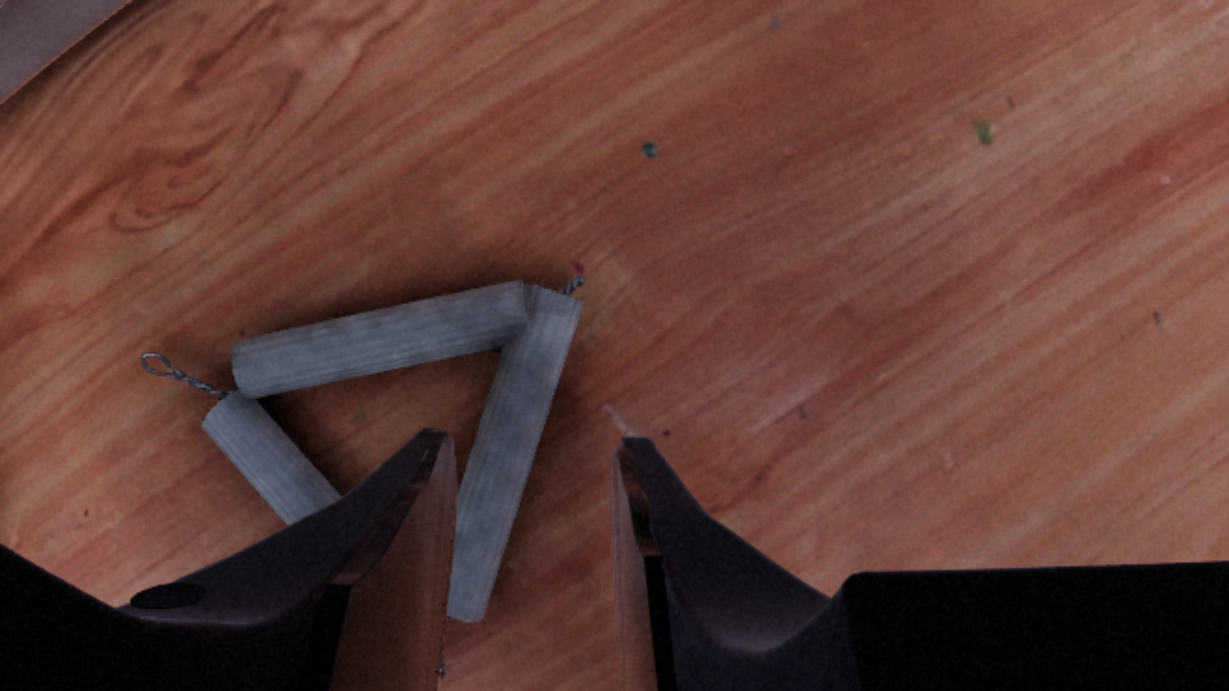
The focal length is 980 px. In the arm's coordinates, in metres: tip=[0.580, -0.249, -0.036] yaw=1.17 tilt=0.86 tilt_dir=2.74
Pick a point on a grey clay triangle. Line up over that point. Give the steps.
Grey clay triangle: pixel (462, 326)
Spot straight below the gripper: (541, 406)
Gap right in the picture ≈ -0.013 m
Gap up in the picture ≈ 0.014 m
Picture right, in the arm's axes = (cos(yaw), sin(yaw)) = (cos(1.17), sin(1.17)) = (0.390, 0.921)
Picture up, in the arm's axes = (-sin(yaw), cos(yaw)) = (-0.921, 0.390)
Move = gap right × picture right + gap up × picture up = -0.013 × (0.390, 0.921) + 0.014 × (-0.921, 0.390) = (-0.018, -0.007) m
Goal = tip + move = (0.580, -0.249) + (-0.018, -0.007) = (0.562, -0.256) m
Distance to move = √((-0.018)² + (-0.007)²) = 0.019 m
Lined up to begin with (within 0.02 m)? 0.019 < 0.02, so yes
